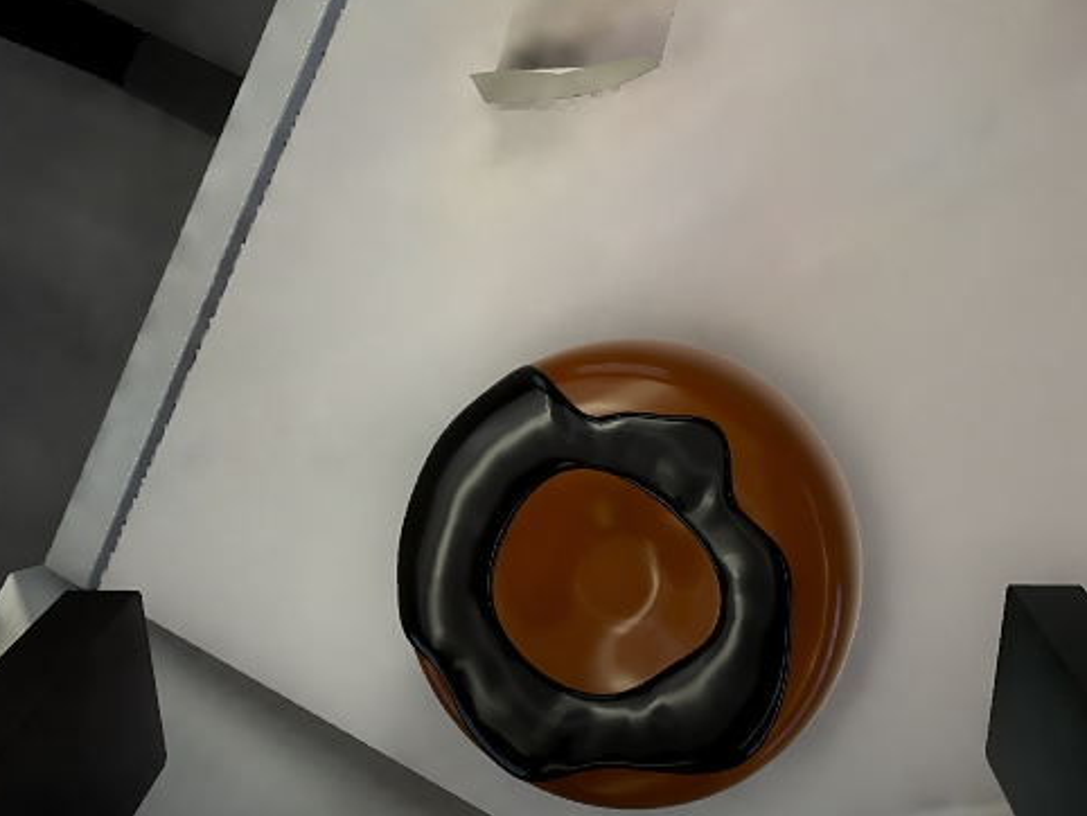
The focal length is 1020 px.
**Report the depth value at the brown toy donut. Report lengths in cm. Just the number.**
12.7

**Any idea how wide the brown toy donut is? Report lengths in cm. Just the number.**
5.6

